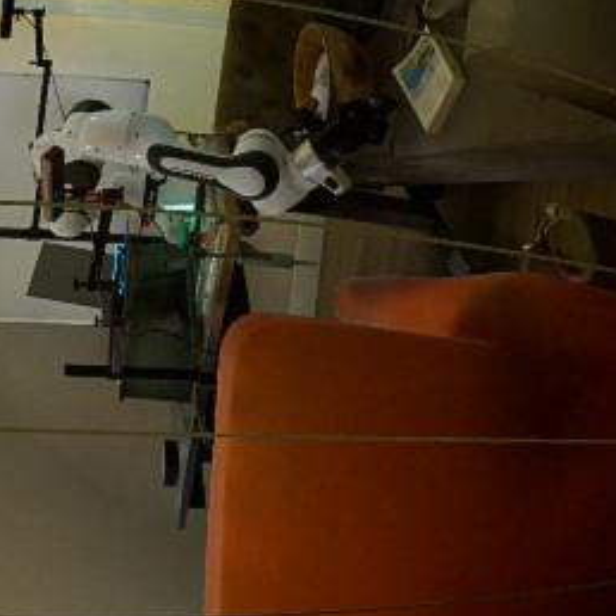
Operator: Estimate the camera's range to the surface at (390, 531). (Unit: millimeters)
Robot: 444 millimetres.
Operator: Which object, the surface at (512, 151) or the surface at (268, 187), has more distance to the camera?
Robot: The surface at (268, 187).
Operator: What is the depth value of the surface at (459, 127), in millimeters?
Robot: 1131 millimetres.
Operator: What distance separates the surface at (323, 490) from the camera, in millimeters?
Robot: 417 millimetres.
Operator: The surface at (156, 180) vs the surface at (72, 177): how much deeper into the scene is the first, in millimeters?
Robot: 376 millimetres.
